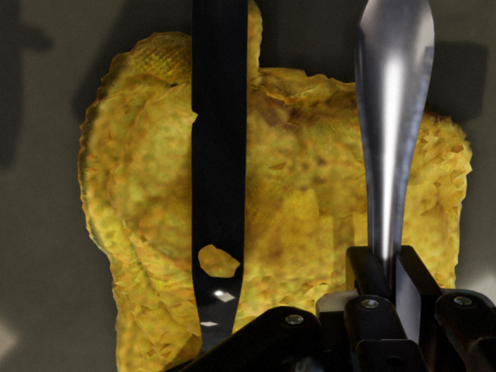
Is the dark utensil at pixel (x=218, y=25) positioned to the left or right of the gripper in this frame?
Options: left | right
=> left
Project the fingertip-to-dark utensil vector onto the approach axis: how long is it?
Options: 2.4 inches | 4.8 inches | 1.7 inches | 3.4 inches
=> 1.7 inches
